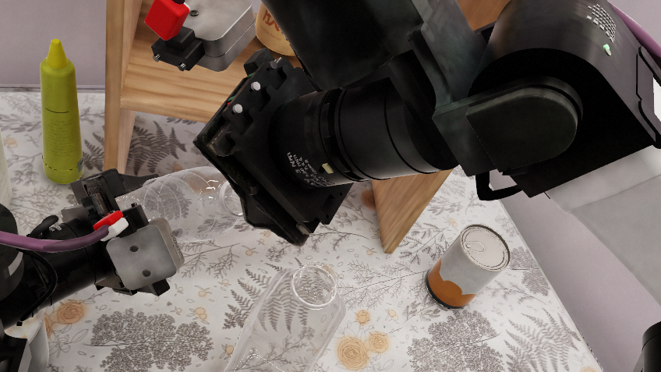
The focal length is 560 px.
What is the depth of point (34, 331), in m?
0.505
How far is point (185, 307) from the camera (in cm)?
67.5
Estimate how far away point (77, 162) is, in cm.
70.8
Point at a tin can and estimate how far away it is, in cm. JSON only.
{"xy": [458, 267], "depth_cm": 74.2}
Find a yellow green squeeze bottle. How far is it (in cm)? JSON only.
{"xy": [63, 119], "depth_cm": 64.3}
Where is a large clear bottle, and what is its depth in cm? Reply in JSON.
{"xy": [305, 314], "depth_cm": 48.0}
